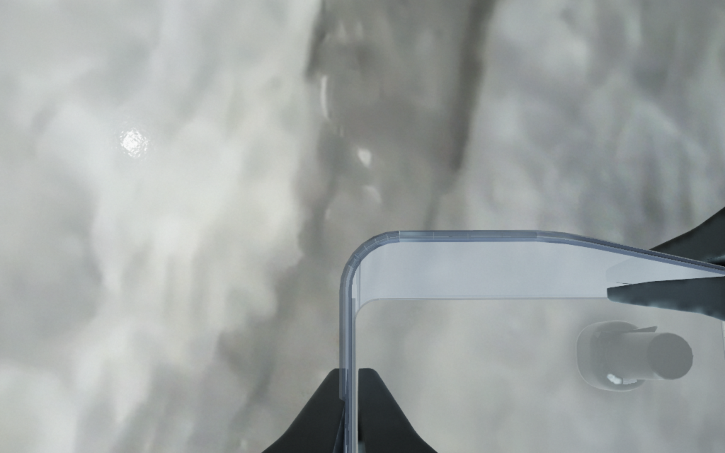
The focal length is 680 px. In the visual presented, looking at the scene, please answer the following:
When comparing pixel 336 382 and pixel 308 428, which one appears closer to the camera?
pixel 308 428

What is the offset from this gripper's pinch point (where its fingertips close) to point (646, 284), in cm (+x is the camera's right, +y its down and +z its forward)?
(7.2, -1.8, 3.9)

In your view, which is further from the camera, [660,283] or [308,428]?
[660,283]

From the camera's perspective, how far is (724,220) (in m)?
0.147

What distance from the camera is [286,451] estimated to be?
0.288 feet

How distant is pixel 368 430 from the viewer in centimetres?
9.5

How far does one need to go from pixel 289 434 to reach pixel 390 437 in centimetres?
1.4

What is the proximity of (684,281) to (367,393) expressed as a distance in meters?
0.088

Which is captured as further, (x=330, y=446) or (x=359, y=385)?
(x=359, y=385)

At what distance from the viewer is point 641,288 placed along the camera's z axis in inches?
6.71

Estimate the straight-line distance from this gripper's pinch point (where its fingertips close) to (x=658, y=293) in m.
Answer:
0.083

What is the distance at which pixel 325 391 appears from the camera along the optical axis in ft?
0.368

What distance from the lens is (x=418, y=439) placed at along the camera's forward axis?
92 millimetres

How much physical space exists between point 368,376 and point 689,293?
8.2cm

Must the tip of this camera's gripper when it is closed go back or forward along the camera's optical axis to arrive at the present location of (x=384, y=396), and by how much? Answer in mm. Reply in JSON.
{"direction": "back", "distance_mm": 21}

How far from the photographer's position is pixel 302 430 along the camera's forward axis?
95 millimetres

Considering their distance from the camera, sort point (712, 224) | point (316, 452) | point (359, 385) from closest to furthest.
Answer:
point (316, 452), point (359, 385), point (712, 224)

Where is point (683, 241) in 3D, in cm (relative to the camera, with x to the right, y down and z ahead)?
(7.4, 0.4, 15.8)

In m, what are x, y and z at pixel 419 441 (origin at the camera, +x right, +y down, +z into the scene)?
(0.008, 0.029, 0.091)

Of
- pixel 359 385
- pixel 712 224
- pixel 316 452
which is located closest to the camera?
pixel 316 452

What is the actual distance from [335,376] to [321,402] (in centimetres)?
1.4

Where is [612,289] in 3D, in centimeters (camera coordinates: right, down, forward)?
(6.6, 1.7, 18.1)

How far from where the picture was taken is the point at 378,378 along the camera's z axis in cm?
12.0

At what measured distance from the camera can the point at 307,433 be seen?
0.307 ft
